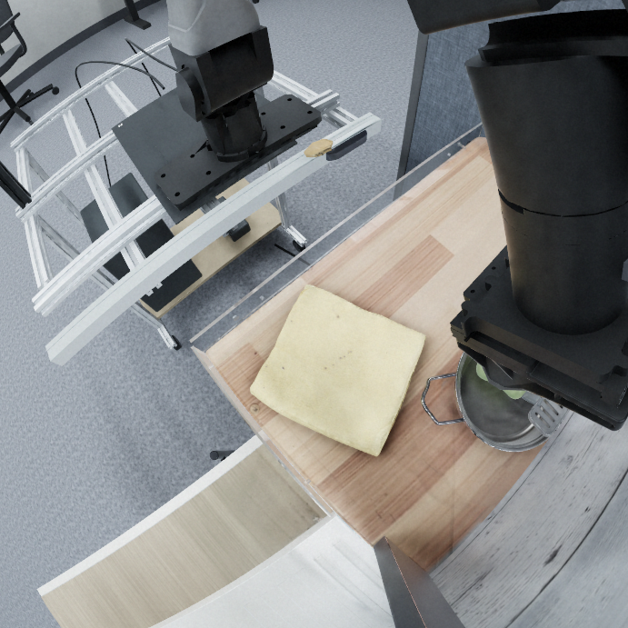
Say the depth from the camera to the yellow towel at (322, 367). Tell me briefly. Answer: 0.26 metres from the camera.
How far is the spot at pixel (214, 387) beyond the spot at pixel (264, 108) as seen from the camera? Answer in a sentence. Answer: The gap is 0.50 metres.
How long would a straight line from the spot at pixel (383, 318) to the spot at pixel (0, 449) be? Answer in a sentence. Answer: I get 1.37 metres.
